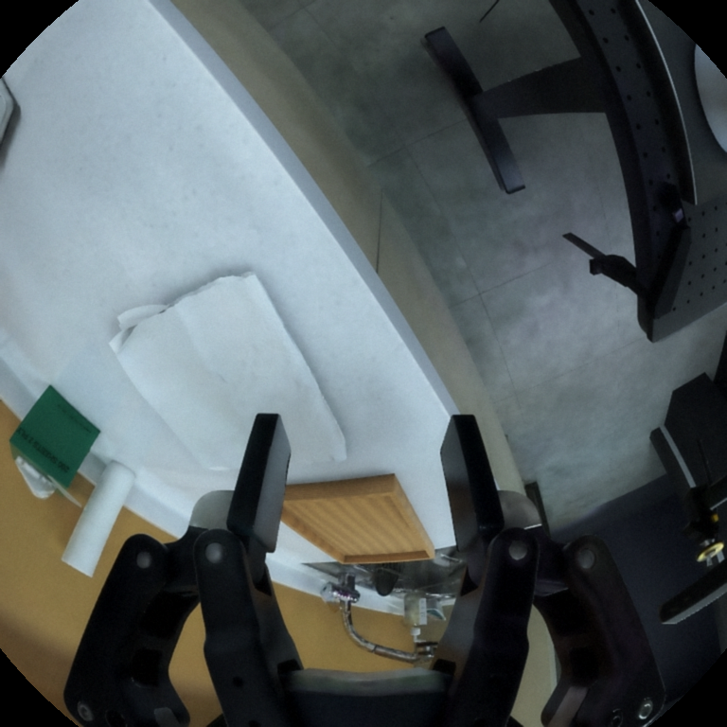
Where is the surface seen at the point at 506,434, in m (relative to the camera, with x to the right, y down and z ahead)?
(0.799, 0.393, 1.621)

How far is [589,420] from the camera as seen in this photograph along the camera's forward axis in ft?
5.034

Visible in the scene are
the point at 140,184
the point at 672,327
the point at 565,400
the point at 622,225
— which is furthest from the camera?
the point at 565,400

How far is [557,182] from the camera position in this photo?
2.657 feet

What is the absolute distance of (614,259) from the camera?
1.069 feet

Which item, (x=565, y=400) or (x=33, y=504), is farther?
(x=565, y=400)

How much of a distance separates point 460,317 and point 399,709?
1.234 metres

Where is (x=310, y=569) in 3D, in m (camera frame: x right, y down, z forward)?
(-0.138, 0.541, 0.708)

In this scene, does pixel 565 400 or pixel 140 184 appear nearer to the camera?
pixel 140 184

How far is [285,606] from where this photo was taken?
26.63 inches

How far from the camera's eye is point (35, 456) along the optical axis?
0.848ft

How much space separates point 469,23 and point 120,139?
41.22 inches

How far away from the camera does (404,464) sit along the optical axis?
342 millimetres

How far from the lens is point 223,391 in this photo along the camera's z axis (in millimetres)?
272

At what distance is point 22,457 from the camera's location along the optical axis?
0.254 m

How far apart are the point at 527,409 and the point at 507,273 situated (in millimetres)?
789

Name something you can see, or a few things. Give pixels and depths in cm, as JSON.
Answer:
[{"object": "faucet", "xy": [331, 590], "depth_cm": 68.2}, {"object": "wooden tray", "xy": [394, 487], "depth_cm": 34.0}, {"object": "soap bottle", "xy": [416, 604], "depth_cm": 92.7}, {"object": "white serviette", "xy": [216, 350], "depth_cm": 24.1}, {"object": "green tissue box", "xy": [54, 427], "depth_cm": 30.2}, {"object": "white paper towel roll", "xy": [77, 549], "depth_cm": 29.0}]

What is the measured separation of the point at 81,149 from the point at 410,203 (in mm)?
941
